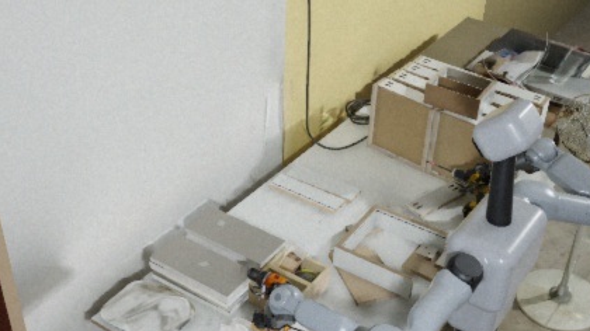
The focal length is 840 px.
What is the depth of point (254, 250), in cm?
280.9
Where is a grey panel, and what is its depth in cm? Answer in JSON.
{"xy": [212, 272], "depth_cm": 271.3}
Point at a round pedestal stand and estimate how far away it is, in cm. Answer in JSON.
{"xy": [554, 303], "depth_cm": 399.5}
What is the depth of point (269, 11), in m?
3.08
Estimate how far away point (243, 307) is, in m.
2.72
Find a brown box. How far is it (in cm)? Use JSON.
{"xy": [444, 96], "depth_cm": 315.5}
